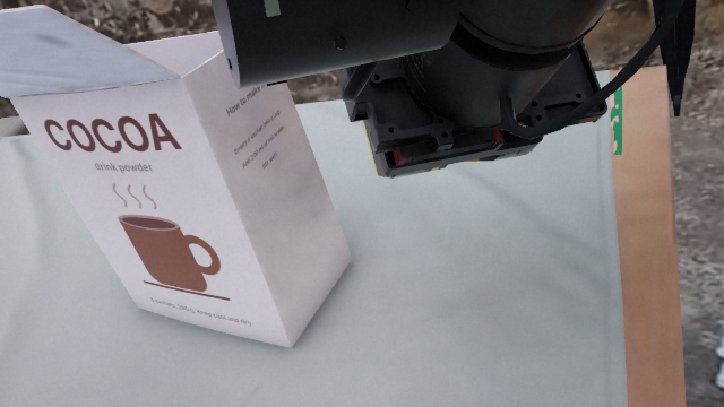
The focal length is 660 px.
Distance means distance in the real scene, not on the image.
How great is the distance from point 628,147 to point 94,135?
1.105 feet

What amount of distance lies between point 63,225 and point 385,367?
38.1cm

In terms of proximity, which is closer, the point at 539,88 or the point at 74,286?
the point at 539,88

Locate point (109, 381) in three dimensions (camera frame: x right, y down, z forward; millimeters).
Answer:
(-152, 107, 397)

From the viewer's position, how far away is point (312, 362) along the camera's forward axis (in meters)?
0.361

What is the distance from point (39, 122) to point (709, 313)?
84.2 cm

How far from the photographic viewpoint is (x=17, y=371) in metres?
0.431

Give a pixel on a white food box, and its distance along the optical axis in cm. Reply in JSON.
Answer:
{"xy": [225, 205], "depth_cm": 33.0}

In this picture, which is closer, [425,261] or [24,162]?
[425,261]

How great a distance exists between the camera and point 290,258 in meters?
0.368

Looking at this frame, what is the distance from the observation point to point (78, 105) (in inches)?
13.38

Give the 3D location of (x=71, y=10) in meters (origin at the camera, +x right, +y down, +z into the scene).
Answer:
(-0.723, -0.480, 1.642)

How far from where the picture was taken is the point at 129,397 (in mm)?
380

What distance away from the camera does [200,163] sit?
0.322m

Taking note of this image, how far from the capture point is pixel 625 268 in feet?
1.159

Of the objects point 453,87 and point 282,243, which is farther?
point 282,243

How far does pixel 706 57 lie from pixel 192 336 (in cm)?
121.7

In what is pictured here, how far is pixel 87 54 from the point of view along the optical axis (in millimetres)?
283
